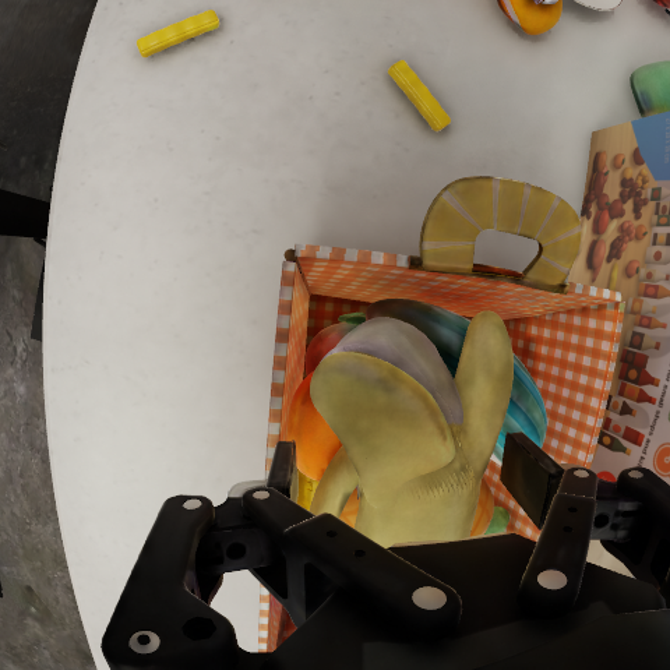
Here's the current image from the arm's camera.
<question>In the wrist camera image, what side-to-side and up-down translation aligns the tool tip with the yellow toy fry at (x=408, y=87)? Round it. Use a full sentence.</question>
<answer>To line the gripper up with the yellow toy fry at (x=408, y=87), it should move 2cm right and 19cm up.</answer>
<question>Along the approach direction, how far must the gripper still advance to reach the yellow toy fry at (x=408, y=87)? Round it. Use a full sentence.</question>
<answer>Along the tool axis, the yellow toy fry at (x=408, y=87) sits beyond the tool tip by 11cm.</answer>
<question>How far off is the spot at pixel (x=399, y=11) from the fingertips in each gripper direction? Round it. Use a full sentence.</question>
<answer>In the end effector's own frame, reaching the spot at pixel (x=399, y=11) takes a move of 2cm right, 25cm up and 12cm forward.</answer>
